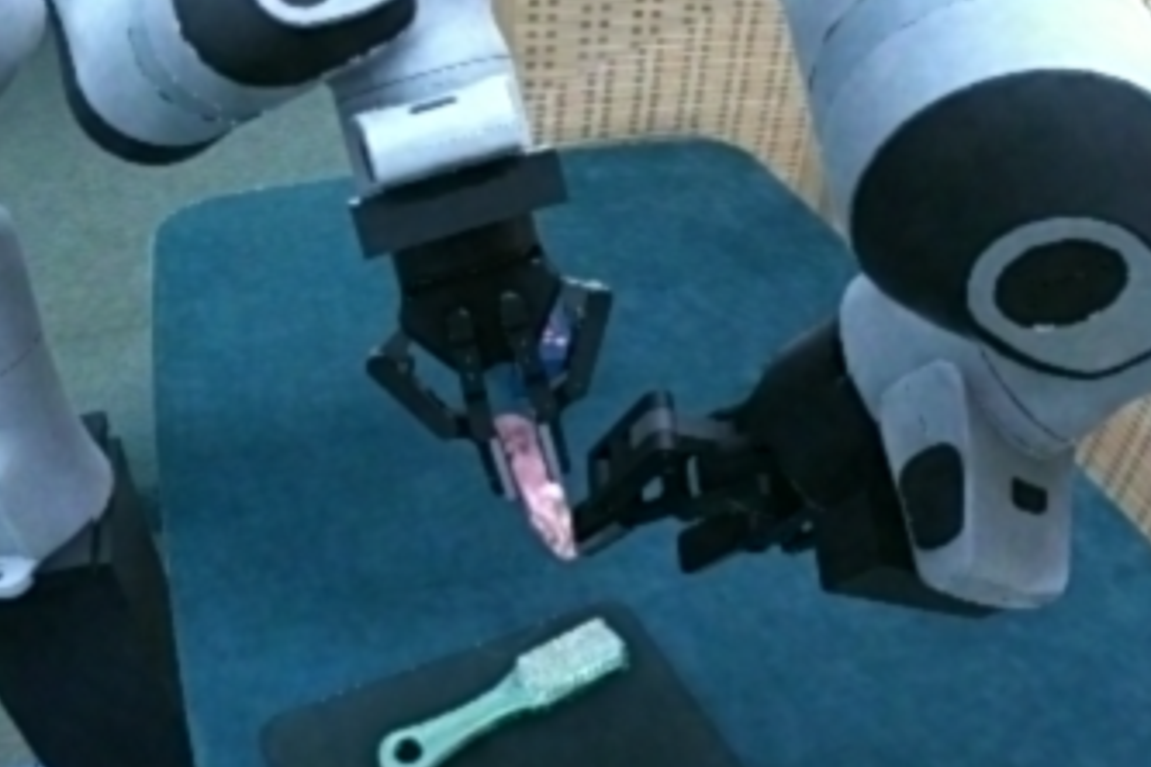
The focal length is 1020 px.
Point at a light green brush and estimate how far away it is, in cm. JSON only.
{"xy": [572, 671], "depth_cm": 57.9}
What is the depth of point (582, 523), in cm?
43.3
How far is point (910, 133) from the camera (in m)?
0.199
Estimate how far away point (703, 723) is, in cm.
59.2
